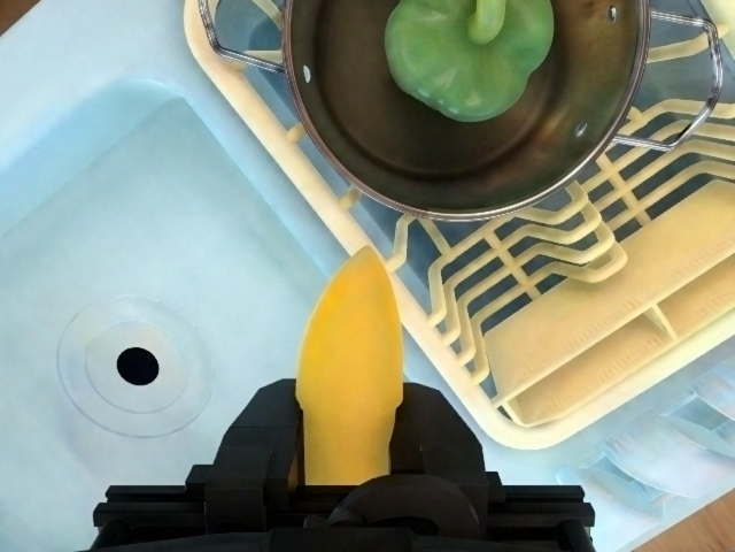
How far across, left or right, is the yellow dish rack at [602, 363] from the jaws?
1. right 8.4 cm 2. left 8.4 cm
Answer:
1
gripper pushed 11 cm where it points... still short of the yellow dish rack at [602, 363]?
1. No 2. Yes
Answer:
1
